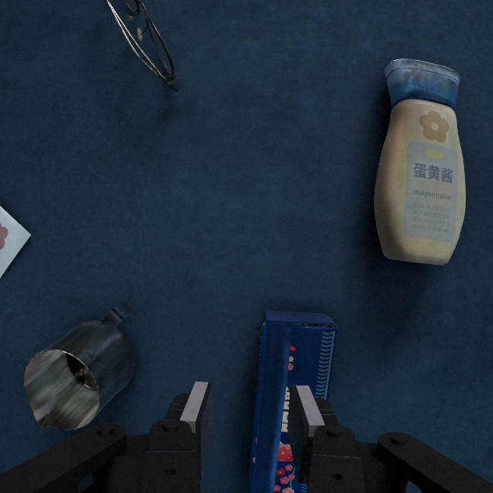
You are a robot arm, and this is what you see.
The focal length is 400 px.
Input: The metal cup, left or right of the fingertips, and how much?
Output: left: 4.1 inches
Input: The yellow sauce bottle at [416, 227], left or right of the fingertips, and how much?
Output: right: 4.5 inches
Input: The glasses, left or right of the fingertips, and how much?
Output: left: 4.0 inches
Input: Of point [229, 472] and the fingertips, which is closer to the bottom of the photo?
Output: point [229, 472]
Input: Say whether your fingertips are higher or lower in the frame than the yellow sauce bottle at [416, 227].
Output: lower
